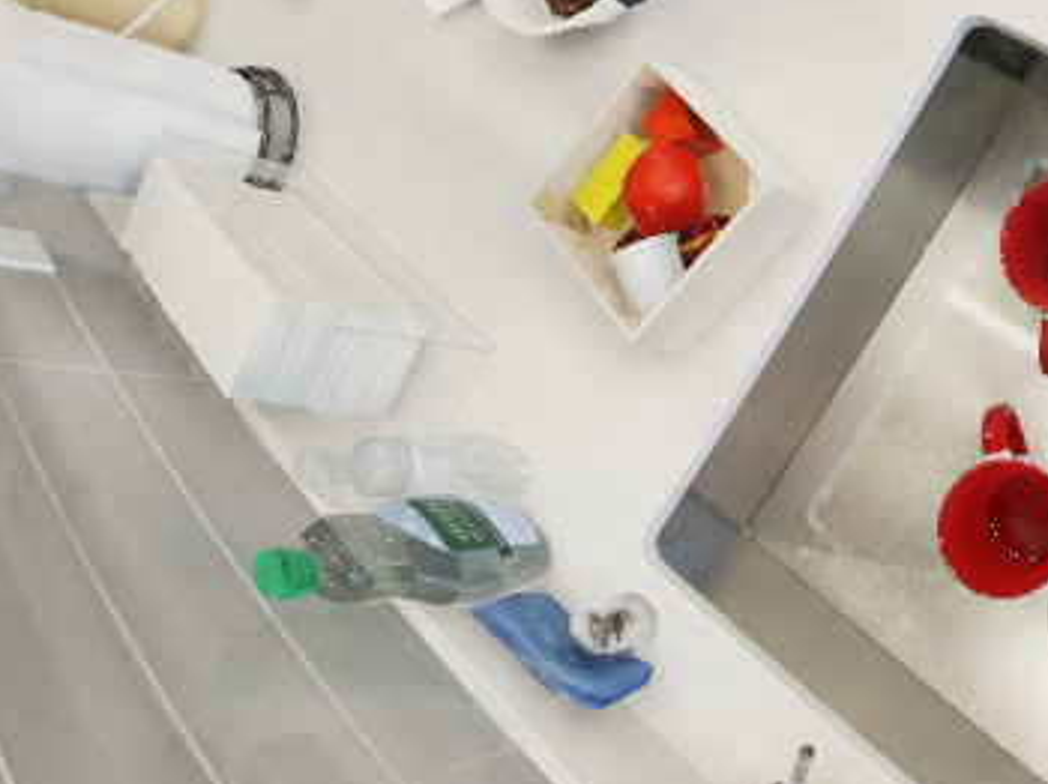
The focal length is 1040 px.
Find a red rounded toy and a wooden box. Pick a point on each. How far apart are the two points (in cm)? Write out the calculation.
Red rounded toy: pixel (675, 184), depth ≈ 63.1 cm
Wooden box: pixel (735, 264), depth ≈ 63.1 cm
Difference in the image plane ≈ 6.2 cm
Depth difference = 63.1 - 63.1 = 0.0 cm
Straight-line distance = sqrt(difference in the image plane^2 + depth difference^2) = sqrt(6.2^2 + 0.0^2) = 6.2 cm
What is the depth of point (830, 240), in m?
0.64
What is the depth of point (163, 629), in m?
0.51
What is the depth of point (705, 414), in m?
0.67
